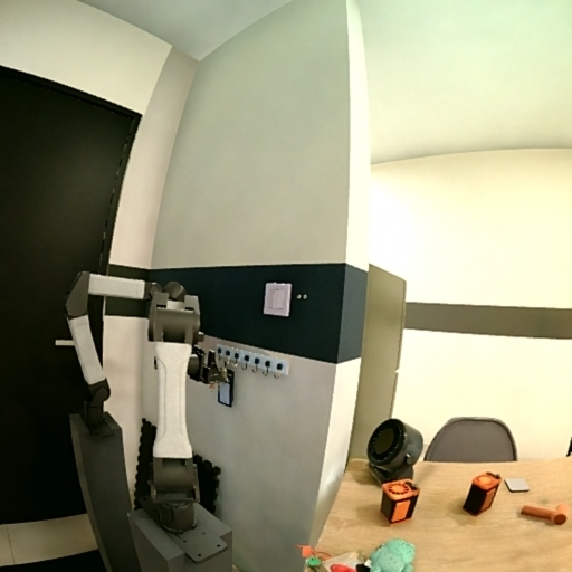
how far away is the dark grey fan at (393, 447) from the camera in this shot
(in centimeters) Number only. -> 64.0
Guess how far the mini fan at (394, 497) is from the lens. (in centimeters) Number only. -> 46.9
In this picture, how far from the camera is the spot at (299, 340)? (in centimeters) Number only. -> 75.9
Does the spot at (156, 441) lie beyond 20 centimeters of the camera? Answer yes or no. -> yes
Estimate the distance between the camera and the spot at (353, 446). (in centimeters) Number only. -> 91.5
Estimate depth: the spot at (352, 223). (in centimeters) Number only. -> 72.7
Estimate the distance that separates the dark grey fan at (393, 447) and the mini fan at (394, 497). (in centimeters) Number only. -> 18.1
